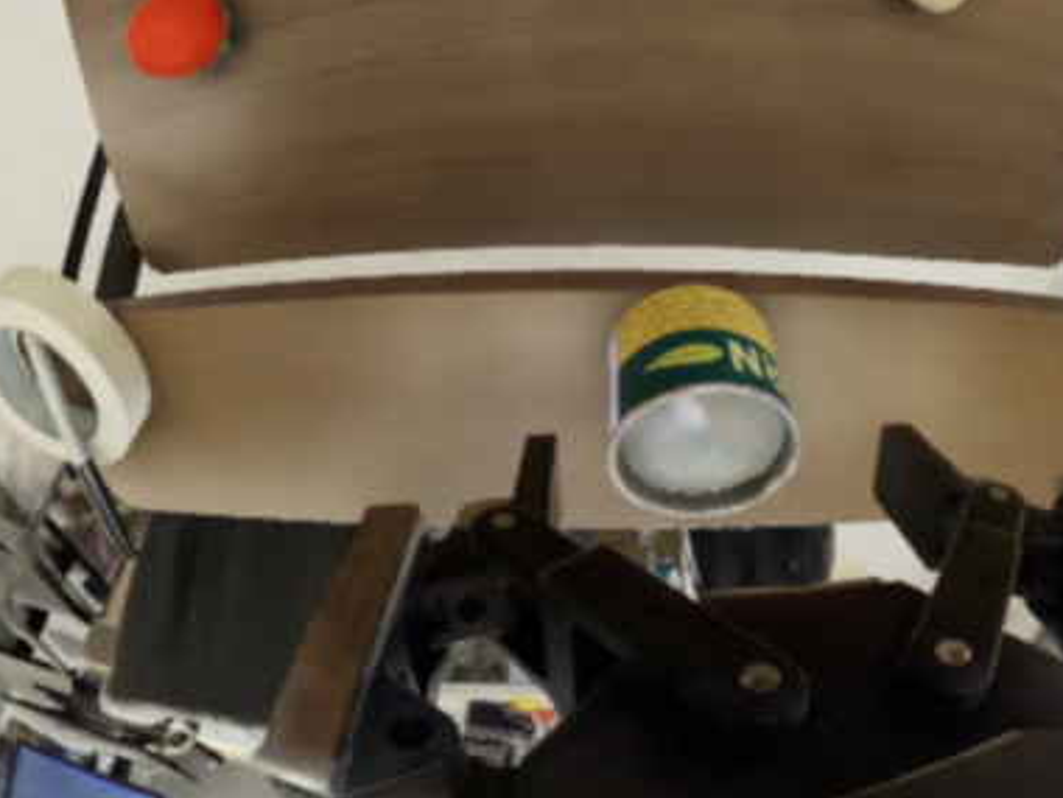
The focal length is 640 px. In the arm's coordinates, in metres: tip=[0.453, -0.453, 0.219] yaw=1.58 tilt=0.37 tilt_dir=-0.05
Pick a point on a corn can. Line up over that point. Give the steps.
Corn can: pixel (686, 371)
Going straight down, the gripper lands at: (659, 154)
Error right in the image ≈ -0.004 m
Error up in the image ≈ -0.003 m
Image right, in the arm's axes = (cos(yaw), sin(yaw)) = (cos(1.58), sin(1.58)) = (-0.009, 1.000)
Image up, in the arm's axes = (-sin(yaw), cos(yaw)) = (-1.000, -0.009)
Move = error right × image right + error up × image up = -0.004 × (-0.009, 1.000) + (-0.003) × (-1.000, -0.009) = (0.003, -0.004) m
Target = tip + move = (0.453, -0.453) + (0.003, -0.004) = (0.456, -0.457) m
Length of the move = √(0.003² + (-0.004)²) = 0.005 m
Lined up before moving (within 0.02 m)? 0.005 < 0.02, so yes
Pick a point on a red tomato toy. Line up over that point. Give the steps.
Red tomato toy: pixel (183, 23)
Going straight down, the gripper lands at: (659, 154)
Error right in the image ≈ -0.223 m
Error up in the image ≈ 0.111 m
Image right, in the arm's axes = (cos(yaw), sin(yaw)) = (cos(1.58), sin(1.58)) = (-0.009, 1.000)
Image up, in the arm's axes = (-sin(yaw), cos(yaw)) = (-1.000, -0.009)
Move = error right × image right + error up × image up = -0.223 × (-0.009, 1.000) + 0.111 × (-1.000, -0.009) = (-0.109, -0.224) m
Target = tip + move = (0.453, -0.453) + (-0.109, -0.224) = (0.344, -0.677) m
Length of the move = √((-0.109)² + (-0.224)²) = 0.249 m
Lined up before moving (within 0.02 m)? 0.249 ≥ 0.02, so no
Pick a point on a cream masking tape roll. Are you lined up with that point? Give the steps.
Cream masking tape roll: pixel (79, 334)
Going straight down, the gripper lands at: (659, 154)
Error right in the image ≈ -0.254 m
Error up in the image ≈ 0.008 m, after correcting for the viewing angle (in raw pixels, the point is below the landing spot)
Image right, in the arm's axes = (cos(yaw), sin(yaw)) = (cos(1.58), sin(1.58)) = (-0.009, 1.000)
Image up, in the arm's axes = (-sin(yaw), cos(yaw)) = (-1.000, -0.009)
Move = error right × image right + error up × image up = -0.254 × (-0.009, 1.000) + 0.008 × (-1.000, -0.009) = (-0.006, -0.254) m
Target = tip + move = (0.453, -0.453) + (-0.006, -0.254) = (0.447, -0.707) m
Length of the move = √((-0.006)² + (-0.254)²) = 0.254 m
Lined up (within 0.02 m)? 0.254 ≥ 0.02, so no
